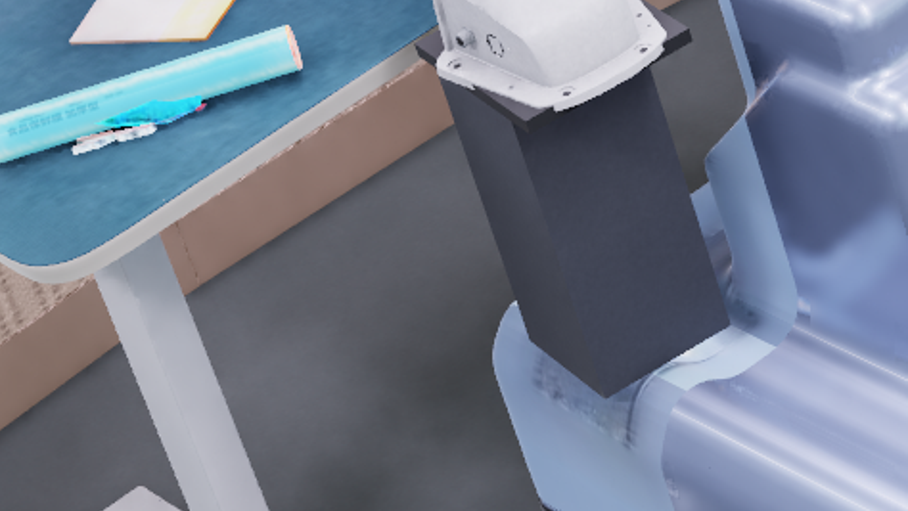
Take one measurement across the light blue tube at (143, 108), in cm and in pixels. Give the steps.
Physical size ≈ 5.7 cm
Endpoints: (132, 73), (151, 131)
Apparent size = sqrt((151 - 132)^2 + (131 - 73)^2) = 61 px
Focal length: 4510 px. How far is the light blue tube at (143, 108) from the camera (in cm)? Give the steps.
Distance = focal length * physical size / apparent size = 4510 * 5.7 / 61 = 421.4 cm
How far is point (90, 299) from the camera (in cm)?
517.3
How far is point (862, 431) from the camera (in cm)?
400.5
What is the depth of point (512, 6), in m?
3.890
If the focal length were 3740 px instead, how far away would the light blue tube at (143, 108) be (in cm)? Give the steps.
Distance = focal length * physical size / apparent size = 3740 * 5.7 / 61 = 349.5 cm
